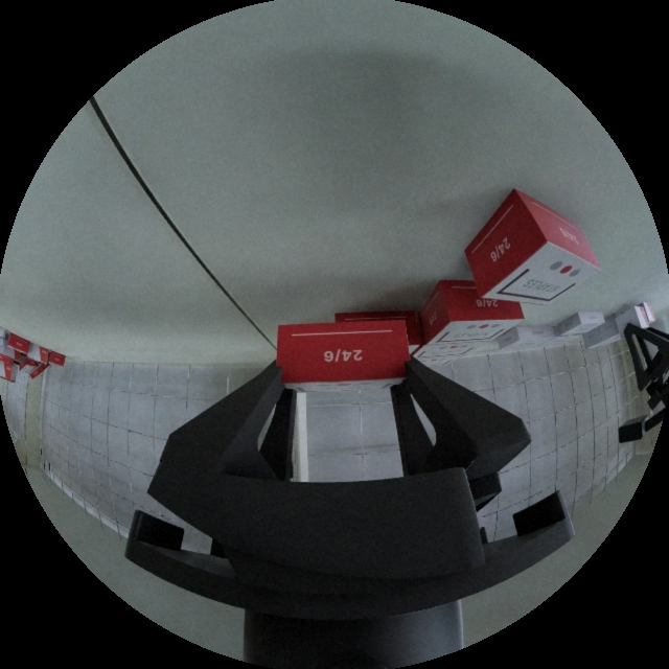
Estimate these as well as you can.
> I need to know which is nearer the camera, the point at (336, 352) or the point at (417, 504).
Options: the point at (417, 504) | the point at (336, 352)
the point at (417, 504)
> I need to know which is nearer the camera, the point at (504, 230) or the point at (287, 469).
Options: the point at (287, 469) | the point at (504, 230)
the point at (504, 230)
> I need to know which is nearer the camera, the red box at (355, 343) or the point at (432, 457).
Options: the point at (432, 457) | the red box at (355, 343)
the point at (432, 457)
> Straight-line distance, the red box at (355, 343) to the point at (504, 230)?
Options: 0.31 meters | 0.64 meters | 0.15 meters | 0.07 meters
0.07 meters
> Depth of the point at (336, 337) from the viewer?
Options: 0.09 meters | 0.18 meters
0.09 meters
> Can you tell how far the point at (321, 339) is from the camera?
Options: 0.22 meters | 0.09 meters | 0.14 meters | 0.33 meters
0.09 meters
